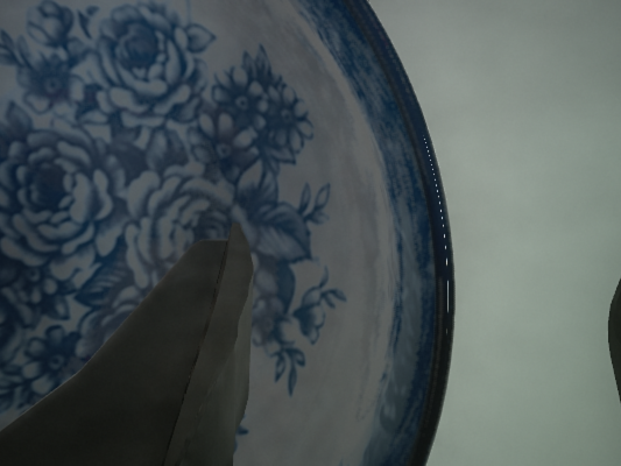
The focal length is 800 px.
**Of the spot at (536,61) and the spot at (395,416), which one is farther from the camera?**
spot at (536,61)

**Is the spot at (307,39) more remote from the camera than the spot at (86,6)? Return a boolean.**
false

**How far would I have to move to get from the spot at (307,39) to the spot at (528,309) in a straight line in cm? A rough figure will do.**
6

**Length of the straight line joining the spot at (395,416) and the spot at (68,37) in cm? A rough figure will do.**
8

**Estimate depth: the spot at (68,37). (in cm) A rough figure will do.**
13

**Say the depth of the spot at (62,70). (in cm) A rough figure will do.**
13

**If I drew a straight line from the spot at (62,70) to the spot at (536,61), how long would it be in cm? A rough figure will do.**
8

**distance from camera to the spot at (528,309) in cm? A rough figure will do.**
14

